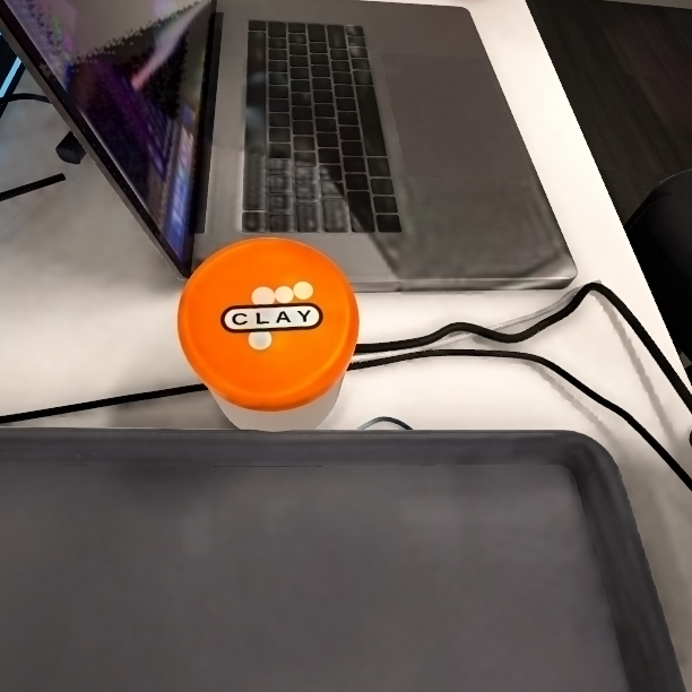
The distance from pixel (511,415) to the black cable at (553,319) is 73 millimeters.
Relative to the camera, the black cable at (553,319) sits at a depth of 298 millimeters.
Pixel (435,460) lies at roughly 247 millimeters from the camera.
For pixel (532,303) versus pixel (655,256), the deeper object is pixel (655,256).
Going straight from pixel (527,421) to pixel (435,460) covers 63 millimeters.
Looking through the camera, pixel (527,421) is about 269 millimeters away.
